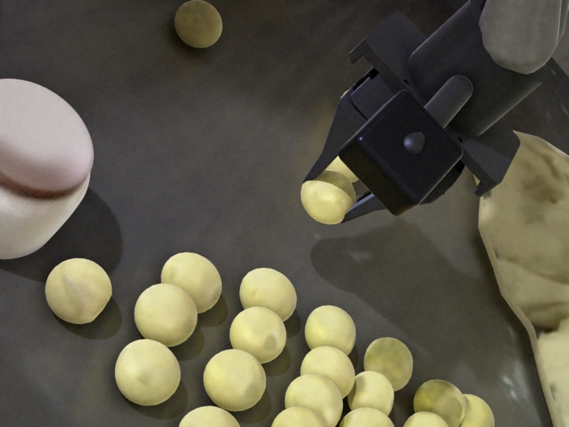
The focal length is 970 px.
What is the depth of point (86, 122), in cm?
55.9
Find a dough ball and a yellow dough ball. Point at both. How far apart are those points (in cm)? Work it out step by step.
Dough ball: pixel (236, 378), depth ≈ 49.8 cm
Yellow dough ball: pixel (333, 203), depth ≈ 55.7 cm
Gap across the image ≈ 10.4 cm
Depth gap = 55.7 - 49.8 = 5.9 cm
Total distance = sqrt(gap across the image^2 + depth gap^2) = sqrt(10.4^2 + 5.9^2) = 12.0 cm
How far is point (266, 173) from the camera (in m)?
0.637
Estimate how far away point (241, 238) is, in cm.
58.9
